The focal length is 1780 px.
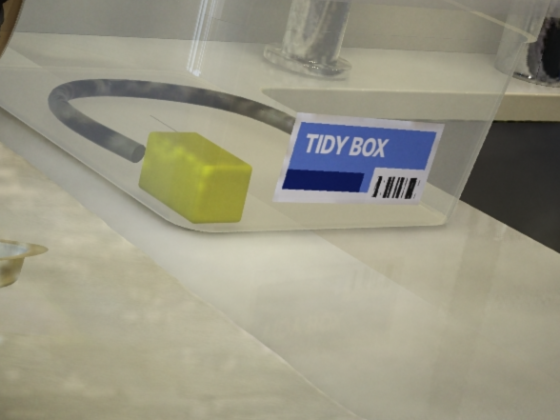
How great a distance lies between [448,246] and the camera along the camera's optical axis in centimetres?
79.7

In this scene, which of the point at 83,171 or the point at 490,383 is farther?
the point at 83,171

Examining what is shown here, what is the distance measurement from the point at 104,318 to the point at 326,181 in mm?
169

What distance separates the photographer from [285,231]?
764 mm

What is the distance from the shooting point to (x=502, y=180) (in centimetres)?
115.6

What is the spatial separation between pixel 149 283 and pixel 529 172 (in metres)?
0.553

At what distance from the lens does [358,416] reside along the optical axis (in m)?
0.586

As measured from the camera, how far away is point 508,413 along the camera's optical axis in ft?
2.055

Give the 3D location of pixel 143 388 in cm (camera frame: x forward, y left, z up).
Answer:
(57.3, 4.4, -5.7)

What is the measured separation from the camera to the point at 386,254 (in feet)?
2.511

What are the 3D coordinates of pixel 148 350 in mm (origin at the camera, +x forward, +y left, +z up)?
(602, 44, -48)

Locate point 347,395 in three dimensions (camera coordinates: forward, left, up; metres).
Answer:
(0.609, -0.023, -0.063)

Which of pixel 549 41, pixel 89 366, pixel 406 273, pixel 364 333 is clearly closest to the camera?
pixel 89 366

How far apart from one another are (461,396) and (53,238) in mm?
169

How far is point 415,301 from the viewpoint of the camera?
0.717 meters

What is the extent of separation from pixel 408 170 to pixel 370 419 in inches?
8.36

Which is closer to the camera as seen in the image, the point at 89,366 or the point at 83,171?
the point at 89,366

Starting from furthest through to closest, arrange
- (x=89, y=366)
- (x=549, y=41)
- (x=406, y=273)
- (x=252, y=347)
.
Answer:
1. (x=549, y=41)
2. (x=406, y=273)
3. (x=252, y=347)
4. (x=89, y=366)

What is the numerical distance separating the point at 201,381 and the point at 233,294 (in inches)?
3.65

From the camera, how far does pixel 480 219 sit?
2.783ft

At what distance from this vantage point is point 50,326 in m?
0.603

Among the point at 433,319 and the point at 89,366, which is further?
the point at 433,319
